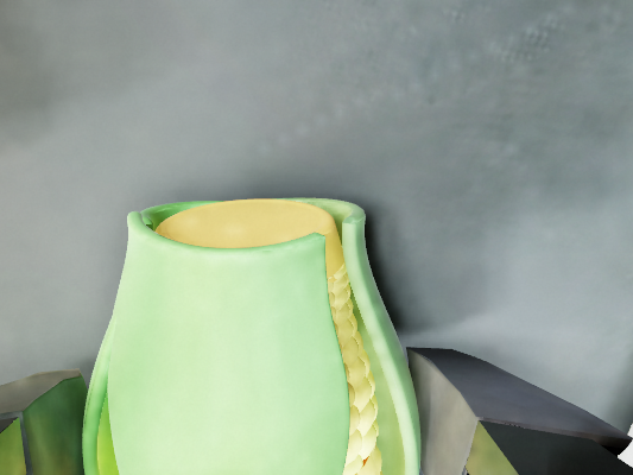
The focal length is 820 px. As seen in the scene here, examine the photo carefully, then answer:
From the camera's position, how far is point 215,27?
12.9cm

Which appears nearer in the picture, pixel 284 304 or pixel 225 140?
pixel 284 304

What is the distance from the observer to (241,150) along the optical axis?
0.135m

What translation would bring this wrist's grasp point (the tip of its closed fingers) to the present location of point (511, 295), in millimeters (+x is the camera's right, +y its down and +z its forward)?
(45, -14, 4)

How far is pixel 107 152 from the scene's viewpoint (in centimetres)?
13.5

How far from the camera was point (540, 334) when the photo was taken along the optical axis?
147 millimetres

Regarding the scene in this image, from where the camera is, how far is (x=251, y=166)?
0.447 ft

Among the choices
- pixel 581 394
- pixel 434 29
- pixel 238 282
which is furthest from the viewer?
pixel 581 394

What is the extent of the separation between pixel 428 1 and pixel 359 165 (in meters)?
0.028

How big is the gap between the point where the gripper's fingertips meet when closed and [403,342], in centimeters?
2.7

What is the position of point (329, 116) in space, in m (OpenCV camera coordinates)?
(0.002, -0.020, 0.133)

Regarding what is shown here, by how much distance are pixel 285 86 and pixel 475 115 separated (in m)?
0.031

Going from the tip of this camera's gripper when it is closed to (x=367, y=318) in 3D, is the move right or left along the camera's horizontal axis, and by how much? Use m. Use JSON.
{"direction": "right", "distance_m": 0.017}

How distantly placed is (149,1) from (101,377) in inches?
2.28

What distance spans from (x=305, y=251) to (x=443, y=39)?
4.6 cm

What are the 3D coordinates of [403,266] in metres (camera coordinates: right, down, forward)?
(0.015, 0.005, 0.142)

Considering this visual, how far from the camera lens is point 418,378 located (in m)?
0.127

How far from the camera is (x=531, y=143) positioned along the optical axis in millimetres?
135

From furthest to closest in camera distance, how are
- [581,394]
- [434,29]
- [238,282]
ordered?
[581,394] > [434,29] > [238,282]

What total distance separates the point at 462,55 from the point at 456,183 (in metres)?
0.021

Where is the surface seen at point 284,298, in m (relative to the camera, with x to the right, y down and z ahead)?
(-0.004, 0.008, 0.105)

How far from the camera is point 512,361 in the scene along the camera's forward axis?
0.487 feet

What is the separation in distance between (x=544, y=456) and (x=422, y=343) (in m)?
0.057

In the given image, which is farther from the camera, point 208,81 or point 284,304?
point 208,81

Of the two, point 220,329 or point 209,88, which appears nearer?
point 220,329

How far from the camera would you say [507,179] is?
0.137 metres
